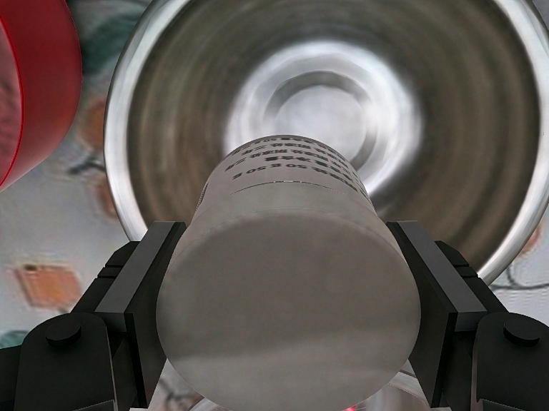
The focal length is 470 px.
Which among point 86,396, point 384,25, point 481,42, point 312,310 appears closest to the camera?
point 86,396

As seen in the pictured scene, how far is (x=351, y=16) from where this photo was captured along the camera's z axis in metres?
0.16

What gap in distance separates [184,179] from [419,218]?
3.51 inches

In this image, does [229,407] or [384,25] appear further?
[384,25]

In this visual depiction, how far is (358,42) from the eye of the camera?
16.7 cm

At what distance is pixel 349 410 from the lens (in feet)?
0.75

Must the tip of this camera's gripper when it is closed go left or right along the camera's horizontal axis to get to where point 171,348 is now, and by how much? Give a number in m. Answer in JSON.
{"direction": "left", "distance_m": 0.023}

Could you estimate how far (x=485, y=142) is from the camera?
15.5 centimetres

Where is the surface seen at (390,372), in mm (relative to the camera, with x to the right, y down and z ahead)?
(23, 34, 95)

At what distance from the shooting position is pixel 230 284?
0.283 feet

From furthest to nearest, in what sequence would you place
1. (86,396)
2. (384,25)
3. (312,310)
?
1. (384,25)
2. (312,310)
3. (86,396)

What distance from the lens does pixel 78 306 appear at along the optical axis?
0.285ft

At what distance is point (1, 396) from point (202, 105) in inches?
4.72

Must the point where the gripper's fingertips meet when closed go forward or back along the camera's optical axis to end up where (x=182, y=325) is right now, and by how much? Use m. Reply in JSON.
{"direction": "back", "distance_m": 0.024}

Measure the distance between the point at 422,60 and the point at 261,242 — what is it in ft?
0.37

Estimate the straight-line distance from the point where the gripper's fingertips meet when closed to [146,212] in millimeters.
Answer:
56

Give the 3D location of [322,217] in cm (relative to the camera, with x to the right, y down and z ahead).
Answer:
(0.8, 0.2, 8.0)

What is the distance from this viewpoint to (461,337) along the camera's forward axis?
0.259 feet

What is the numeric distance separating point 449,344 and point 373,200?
0.372 feet

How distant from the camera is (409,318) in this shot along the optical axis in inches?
3.53

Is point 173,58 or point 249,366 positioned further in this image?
point 173,58

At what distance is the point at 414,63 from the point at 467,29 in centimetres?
3.1

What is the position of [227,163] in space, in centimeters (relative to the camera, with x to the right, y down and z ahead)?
(-1.2, -1.0, 11.8)

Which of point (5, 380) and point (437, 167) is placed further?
point (437, 167)

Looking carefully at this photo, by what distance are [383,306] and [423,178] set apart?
0.10m

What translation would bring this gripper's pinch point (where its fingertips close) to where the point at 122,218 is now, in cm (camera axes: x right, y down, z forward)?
(-5.0, -0.9, 3.3)

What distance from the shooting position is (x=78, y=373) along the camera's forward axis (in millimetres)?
65
